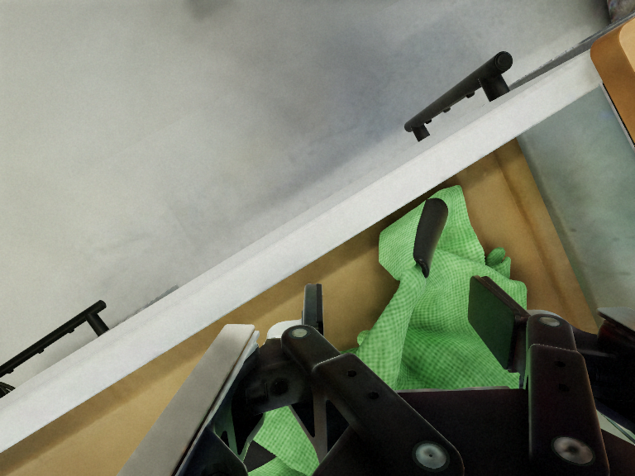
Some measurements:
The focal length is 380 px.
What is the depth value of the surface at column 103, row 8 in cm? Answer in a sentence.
The surface at column 103, row 8 has a depth from the camera of 64.0 cm.
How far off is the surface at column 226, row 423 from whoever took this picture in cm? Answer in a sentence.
The surface at column 226, row 423 sits 9.4 cm from the camera.
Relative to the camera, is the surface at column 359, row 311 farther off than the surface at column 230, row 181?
No
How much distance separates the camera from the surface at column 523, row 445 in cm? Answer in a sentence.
The surface at column 523, row 445 has a depth from the camera of 7.8 cm.
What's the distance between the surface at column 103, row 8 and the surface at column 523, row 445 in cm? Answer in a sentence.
The direct distance between the surface at column 103, row 8 and the surface at column 523, row 445 works out to 80.8 cm.
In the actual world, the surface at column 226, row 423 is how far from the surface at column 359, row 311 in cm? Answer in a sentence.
The estimated distance from the surface at column 359, row 311 to the surface at column 226, row 423 is 12.4 cm.
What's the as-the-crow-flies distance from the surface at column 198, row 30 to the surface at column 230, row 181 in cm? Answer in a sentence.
Between the surface at column 198, row 30 and the surface at column 230, row 181, the distance is 25.9 cm.
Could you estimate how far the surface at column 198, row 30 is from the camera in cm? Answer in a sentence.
From the lens, the surface at column 198, row 30 is about 65.3 cm away.
